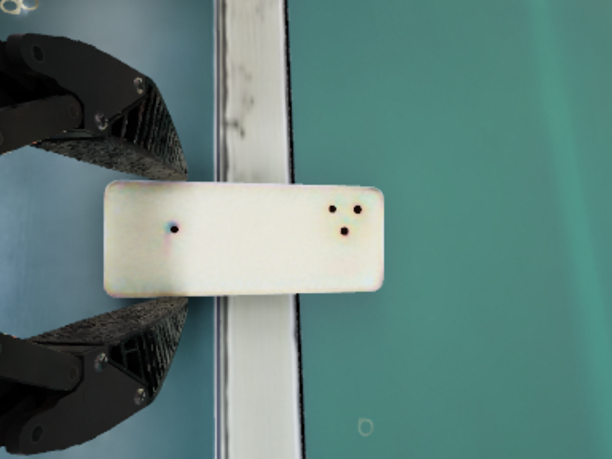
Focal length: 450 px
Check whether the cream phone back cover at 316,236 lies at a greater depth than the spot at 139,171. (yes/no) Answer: yes
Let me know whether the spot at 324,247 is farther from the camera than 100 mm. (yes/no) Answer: yes
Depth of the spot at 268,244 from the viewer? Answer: The spot at 268,244 sits about 20.1 cm away.
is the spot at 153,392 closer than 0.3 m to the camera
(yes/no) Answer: yes
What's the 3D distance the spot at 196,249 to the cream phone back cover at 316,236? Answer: I get 5.2 cm.
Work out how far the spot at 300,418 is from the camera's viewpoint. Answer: Depth: 22.0 cm.
